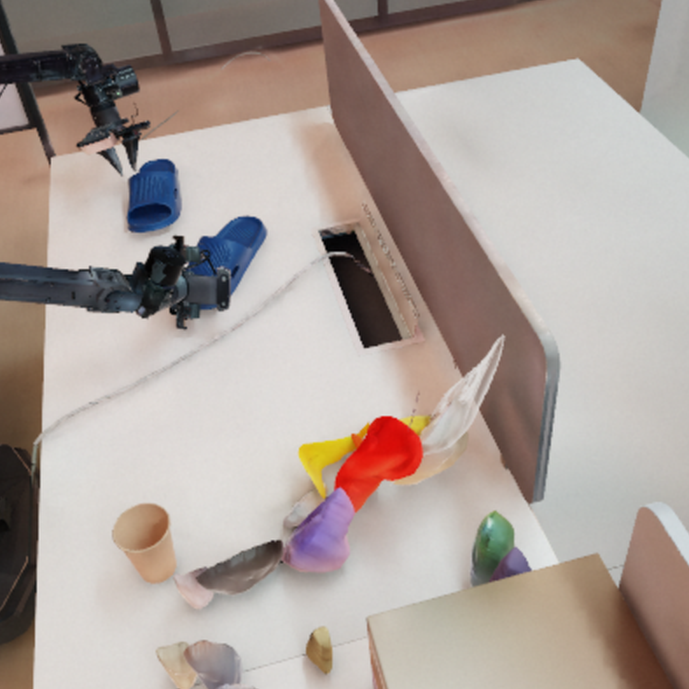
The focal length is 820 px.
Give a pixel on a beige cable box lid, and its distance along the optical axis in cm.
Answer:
(378,249), 161.2 cm

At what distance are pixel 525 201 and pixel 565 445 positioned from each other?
65.7 cm

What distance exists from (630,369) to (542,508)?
32.6cm

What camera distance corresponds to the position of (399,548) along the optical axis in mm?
1160

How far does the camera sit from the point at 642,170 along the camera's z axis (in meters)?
1.788

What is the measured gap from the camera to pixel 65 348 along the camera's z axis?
150.9 cm

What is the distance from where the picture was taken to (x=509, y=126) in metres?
1.963

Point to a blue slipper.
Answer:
(154, 205)

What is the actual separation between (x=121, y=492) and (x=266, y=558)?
0.303 meters

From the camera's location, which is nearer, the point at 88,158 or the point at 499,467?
the point at 499,467

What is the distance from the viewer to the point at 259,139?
200.8 cm

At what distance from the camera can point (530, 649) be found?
861 millimetres

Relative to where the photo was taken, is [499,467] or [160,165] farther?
[160,165]

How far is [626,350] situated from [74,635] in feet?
3.185

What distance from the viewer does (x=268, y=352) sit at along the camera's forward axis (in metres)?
1.463

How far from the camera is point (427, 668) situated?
85.4 cm

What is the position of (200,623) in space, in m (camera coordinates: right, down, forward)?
(-0.192, 0.370, 1.101)

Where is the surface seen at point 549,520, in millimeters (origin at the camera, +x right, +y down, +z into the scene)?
(293, 250, 1174)

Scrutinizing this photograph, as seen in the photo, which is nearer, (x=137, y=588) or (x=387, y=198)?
(x=137, y=588)
